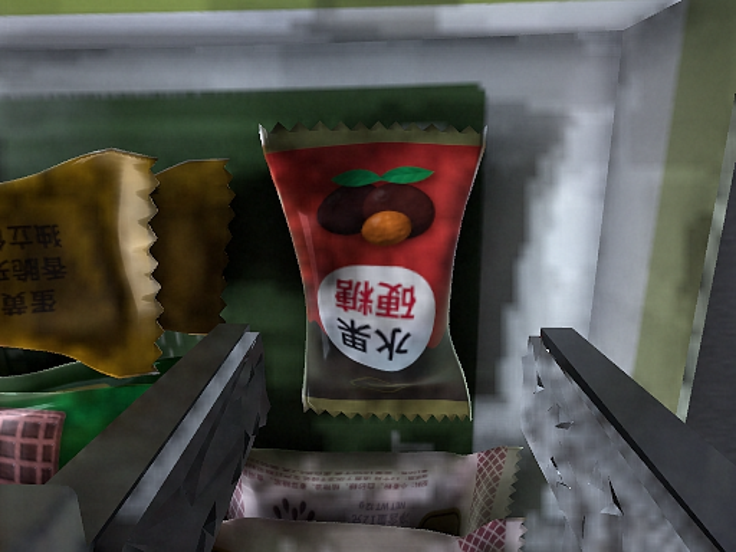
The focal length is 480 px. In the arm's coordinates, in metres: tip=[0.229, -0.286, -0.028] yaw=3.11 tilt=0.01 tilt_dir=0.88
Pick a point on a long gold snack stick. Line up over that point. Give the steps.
Long gold snack stick: at (97, 311)
Where the gripper would land: (391, 308)
Error right in the picture ≈ -0.049 m
Error up in the picture ≈ 0.005 m
Picture right, in the arm's axes = (cos(yaw), sin(yaw)) = (cos(3.11), sin(3.11)) = (-1.000, 0.032)
Picture up, in the arm's axes = (-sin(yaw), cos(yaw)) = (-0.032, -1.000)
Move = error right × picture right + error up × picture up = -0.049 × (-1.000, 0.032) + 0.005 × (-0.032, -1.000) = (0.049, -0.007) m
Target = tip + move = (0.229, -0.286) + (0.049, -0.007) = (0.278, -0.293) m
Length of the move = √(0.049² + (-0.007)²) = 0.049 m
Already lined up (within 0.02 m)? 0.049 ≥ 0.02, so no
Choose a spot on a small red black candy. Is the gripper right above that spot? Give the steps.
Small red black candy: at (338, 187)
Where the gripper would land: (391, 308)
Error right in the picture ≈ -0.011 m
Error up in the picture ≈ 0.024 m
Picture right, in the arm's axes = (cos(yaw), sin(yaw)) = (cos(3.11), sin(3.11)) = (-1.000, 0.032)
Picture up, in the arm's axes = (-sin(yaw), cos(yaw)) = (-0.032, -1.000)
Move = error right × picture right + error up × picture up = -0.011 × (-1.000, 0.032) + 0.024 × (-0.032, -1.000) = (0.010, -0.024) m
Target = tip + move = (0.229, -0.286) + (0.010, -0.024) = (0.239, -0.310) m
Length of the move = √(0.010² + (-0.024)²) = 0.026 m
Lined up (within 0.02 m)? 0.026 ≥ 0.02, so no
